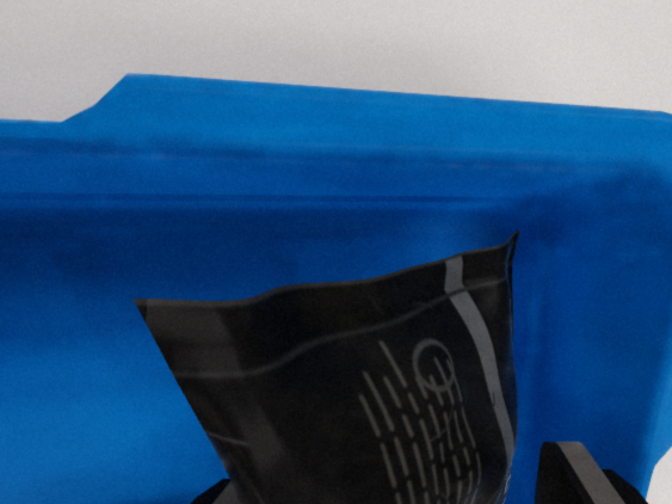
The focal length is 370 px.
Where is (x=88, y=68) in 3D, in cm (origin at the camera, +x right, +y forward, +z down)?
(-6.7, 13.2, -5.1)

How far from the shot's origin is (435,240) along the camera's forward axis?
13.6cm

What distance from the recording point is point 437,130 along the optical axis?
63mm

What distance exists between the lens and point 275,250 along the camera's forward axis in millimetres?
136

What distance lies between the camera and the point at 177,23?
0.427 feet

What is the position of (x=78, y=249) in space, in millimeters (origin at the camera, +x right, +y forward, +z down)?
(-76, 135, 2)

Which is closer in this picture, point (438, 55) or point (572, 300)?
point (572, 300)

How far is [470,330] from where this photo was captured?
74 mm

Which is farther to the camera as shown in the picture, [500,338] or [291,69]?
[291,69]

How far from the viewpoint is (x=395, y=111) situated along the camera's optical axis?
0.06 metres

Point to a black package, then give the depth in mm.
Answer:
(398,468), 53 mm

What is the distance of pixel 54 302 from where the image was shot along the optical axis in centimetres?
13.7

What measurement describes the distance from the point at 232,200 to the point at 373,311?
2.51 inches

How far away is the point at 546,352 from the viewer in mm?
113

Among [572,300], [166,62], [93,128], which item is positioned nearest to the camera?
[93,128]

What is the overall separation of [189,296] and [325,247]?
0.05m

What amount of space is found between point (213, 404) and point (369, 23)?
12.9cm

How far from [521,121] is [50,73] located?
0.13 metres
